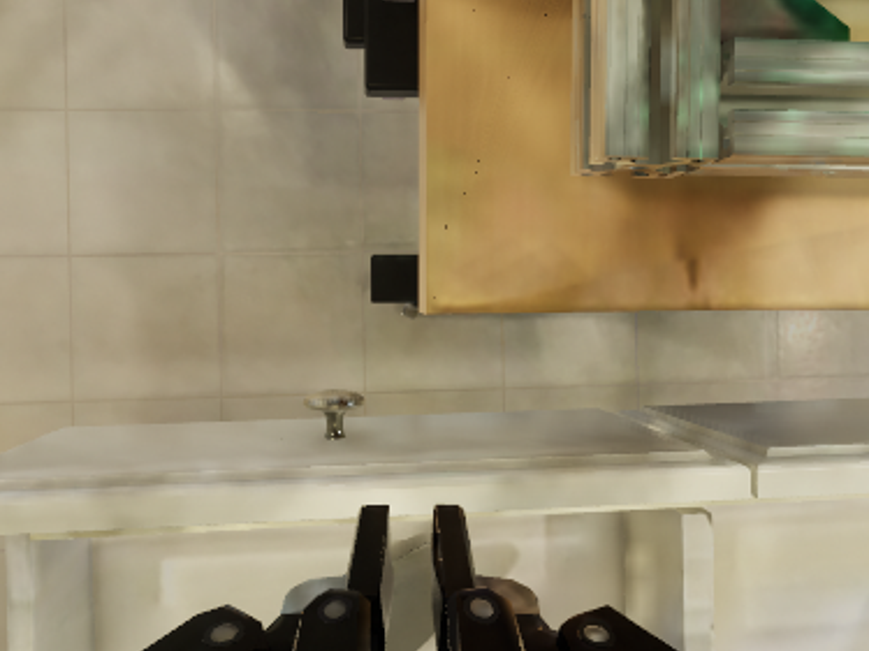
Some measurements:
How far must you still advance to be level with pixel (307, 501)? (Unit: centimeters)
10.2 centimeters more.

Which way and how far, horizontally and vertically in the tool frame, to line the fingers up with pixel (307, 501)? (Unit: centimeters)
Move 4.1 centimeters left and 4.2 centimeters down.

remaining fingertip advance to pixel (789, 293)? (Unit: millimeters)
About 112 millimeters, forward only.

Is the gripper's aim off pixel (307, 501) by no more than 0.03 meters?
no

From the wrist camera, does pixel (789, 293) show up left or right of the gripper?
I'd say right.

